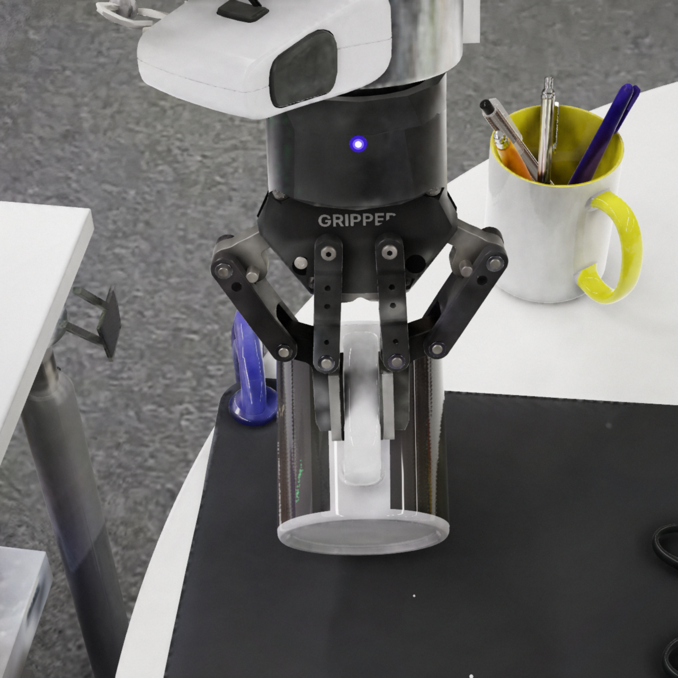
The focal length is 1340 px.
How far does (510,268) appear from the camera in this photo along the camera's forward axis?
854 mm

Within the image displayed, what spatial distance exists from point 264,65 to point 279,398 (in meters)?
0.257

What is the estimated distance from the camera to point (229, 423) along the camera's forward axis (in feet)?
2.626

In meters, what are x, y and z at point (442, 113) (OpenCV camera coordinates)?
(0.042, -0.091, 0.545)

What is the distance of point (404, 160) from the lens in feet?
1.740

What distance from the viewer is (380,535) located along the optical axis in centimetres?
68.6

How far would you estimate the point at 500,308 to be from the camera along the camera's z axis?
86.4 cm

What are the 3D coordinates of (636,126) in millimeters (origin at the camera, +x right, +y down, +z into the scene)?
(219, -156, 988)

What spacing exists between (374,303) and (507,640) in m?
0.256

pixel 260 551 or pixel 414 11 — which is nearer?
pixel 414 11

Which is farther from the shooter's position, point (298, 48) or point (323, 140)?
point (323, 140)

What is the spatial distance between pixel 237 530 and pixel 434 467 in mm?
140

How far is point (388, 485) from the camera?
644mm

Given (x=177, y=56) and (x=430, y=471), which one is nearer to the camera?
(x=177, y=56)

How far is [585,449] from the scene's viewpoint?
78.2cm

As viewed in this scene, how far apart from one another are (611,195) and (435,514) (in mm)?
254

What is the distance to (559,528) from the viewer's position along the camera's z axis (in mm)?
745
